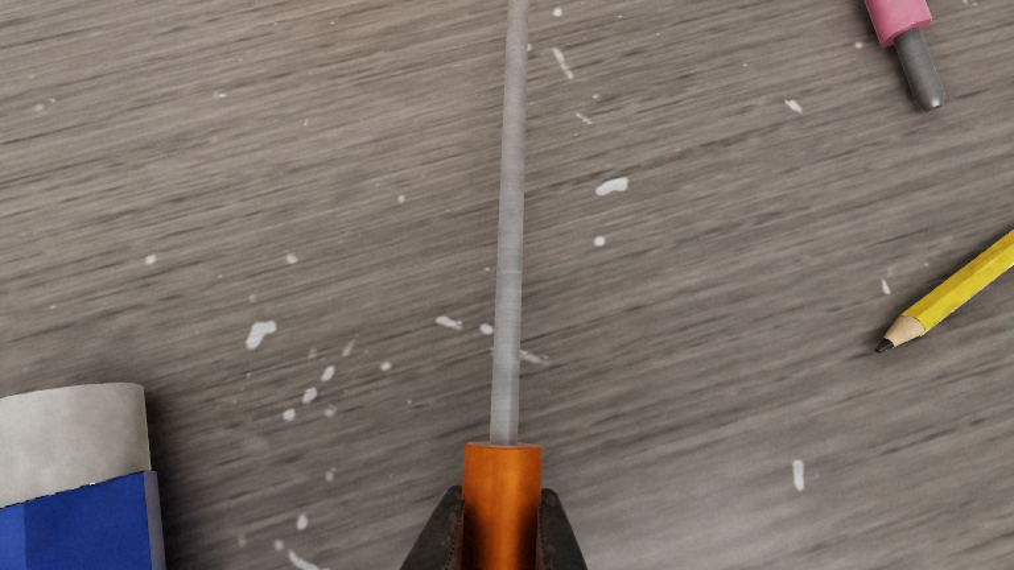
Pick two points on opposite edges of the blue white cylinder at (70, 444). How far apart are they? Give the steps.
Physical size ≈ 2.6 cm
Edges: (63, 388), (77, 487)
Size in the image = √((77 − 63)² + (487 − 388)²) = 100 px
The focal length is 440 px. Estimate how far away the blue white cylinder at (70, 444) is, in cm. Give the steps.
Distance from the camera = focal length × physical size / size in the image = 440 × 2.6 / 100 = 11.4 cm
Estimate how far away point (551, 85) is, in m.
0.174
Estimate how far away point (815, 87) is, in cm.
17.5
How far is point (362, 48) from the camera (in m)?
0.178
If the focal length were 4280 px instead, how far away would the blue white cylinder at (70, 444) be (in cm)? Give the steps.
Distance from the camera = focal length × physical size / size in the image = 4280 × 2.6 / 100 = 111.3 cm
